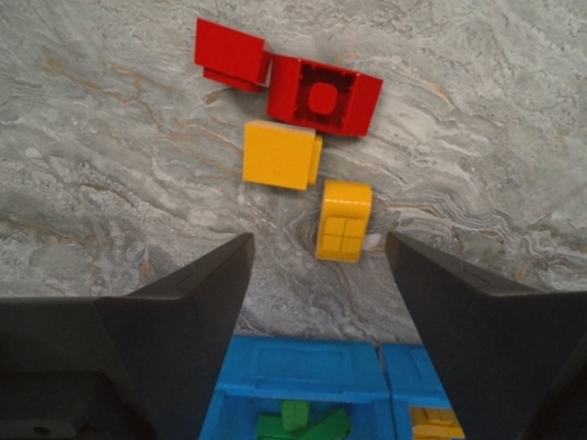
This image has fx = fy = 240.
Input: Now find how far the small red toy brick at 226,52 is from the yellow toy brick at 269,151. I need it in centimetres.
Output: around 5.0 centimeters
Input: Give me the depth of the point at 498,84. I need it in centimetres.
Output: around 13.5 centimeters
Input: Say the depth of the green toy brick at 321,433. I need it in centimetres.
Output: around 26.2 centimeters
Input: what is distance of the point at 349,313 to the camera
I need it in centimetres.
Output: around 22.9 centimeters
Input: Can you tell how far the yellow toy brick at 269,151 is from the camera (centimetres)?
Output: around 13.4 centimeters
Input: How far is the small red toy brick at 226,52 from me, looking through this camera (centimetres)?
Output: around 11.5 centimeters
